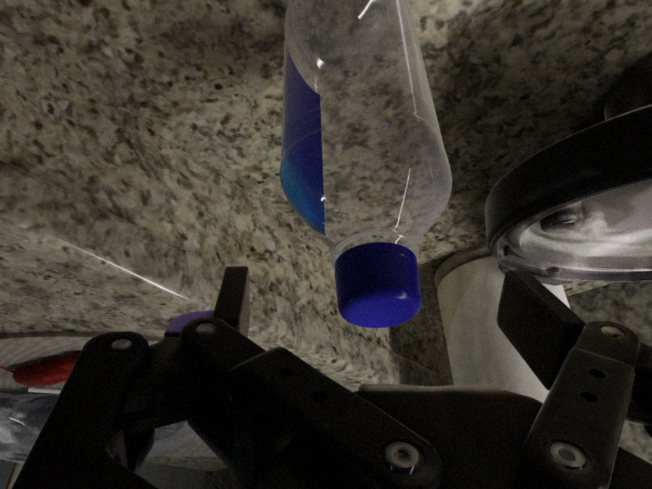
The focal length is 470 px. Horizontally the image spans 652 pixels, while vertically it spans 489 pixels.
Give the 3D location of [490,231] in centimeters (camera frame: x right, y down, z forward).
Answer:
(10.2, -0.8, 29.6)

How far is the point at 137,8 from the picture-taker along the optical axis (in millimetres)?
251

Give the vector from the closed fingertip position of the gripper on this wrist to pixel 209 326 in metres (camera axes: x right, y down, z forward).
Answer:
(-0.043, 0.007, -0.063)

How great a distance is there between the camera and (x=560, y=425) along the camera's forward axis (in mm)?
80

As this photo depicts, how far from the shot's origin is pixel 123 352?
9.9 centimetres

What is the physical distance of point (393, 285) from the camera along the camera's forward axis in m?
0.152

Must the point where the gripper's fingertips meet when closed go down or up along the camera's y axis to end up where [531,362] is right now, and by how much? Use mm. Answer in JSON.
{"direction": "down", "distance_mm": 22}

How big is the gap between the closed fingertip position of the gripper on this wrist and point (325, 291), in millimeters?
240

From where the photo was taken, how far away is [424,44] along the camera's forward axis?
0.910ft

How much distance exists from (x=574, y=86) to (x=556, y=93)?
0.010 m

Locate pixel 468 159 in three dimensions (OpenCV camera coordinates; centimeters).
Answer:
(10.6, -6.4, 35.8)

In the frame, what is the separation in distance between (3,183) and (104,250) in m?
0.056

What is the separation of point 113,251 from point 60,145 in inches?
2.74

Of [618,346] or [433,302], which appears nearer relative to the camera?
[618,346]

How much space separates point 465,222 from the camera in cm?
42.4

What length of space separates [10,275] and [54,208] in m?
0.052

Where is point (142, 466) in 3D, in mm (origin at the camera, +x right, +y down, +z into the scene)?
(-382, 462, 962)

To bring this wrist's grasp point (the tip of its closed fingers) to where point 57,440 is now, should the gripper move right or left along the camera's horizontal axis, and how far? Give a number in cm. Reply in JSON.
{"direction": "left", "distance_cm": 6.0}

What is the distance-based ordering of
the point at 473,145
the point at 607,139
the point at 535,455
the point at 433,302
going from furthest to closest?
the point at 433,302 → the point at 473,145 → the point at 607,139 → the point at 535,455

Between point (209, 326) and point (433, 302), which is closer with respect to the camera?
point (209, 326)

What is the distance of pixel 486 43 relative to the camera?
27.8 centimetres

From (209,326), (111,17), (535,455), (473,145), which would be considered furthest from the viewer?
(473,145)

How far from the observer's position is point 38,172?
24.5 cm

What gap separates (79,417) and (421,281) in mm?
454

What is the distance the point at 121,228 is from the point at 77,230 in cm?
2.6

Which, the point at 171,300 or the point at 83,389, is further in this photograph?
the point at 171,300

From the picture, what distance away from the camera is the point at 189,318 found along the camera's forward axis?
12.4cm
